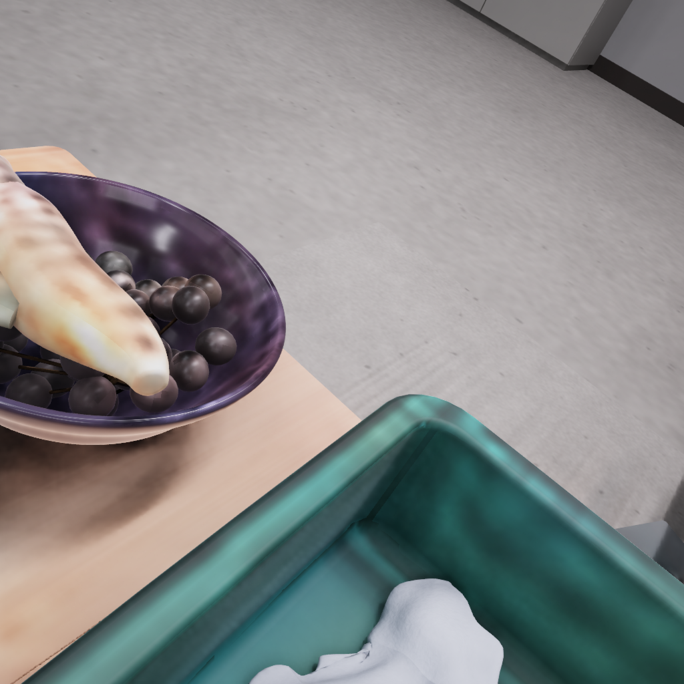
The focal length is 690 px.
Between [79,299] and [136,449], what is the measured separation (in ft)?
0.331

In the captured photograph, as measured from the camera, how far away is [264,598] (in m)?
0.257

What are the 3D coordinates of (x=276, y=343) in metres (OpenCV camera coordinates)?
(-0.028, 0.001, 0.298)

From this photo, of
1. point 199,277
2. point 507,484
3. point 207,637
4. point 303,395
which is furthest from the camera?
point 303,395

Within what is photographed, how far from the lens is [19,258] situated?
0.773 feet

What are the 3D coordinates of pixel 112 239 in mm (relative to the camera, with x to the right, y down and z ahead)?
(-116, -52, 347)

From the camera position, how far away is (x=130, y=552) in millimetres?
271

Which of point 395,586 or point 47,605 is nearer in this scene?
point 47,605

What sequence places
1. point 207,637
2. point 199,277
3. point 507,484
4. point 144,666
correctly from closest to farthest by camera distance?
point 144,666 → point 207,637 → point 507,484 → point 199,277

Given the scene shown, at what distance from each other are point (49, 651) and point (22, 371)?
124 mm

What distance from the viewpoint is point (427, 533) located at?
30.4cm

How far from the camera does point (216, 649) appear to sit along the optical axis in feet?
0.806

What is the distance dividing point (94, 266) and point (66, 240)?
0.054 ft

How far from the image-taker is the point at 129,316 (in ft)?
0.765

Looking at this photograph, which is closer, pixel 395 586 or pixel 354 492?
pixel 354 492

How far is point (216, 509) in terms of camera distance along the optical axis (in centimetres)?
30.1

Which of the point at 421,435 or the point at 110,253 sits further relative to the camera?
the point at 110,253

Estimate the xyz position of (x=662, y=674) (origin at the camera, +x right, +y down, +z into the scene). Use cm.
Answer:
(12.2, 12.6, 26.1)

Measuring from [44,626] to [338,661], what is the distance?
0.106 metres

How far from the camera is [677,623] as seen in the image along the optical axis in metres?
0.250

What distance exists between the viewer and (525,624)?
0.291 m

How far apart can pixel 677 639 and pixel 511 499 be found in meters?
0.075

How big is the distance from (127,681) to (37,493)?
0.133 metres
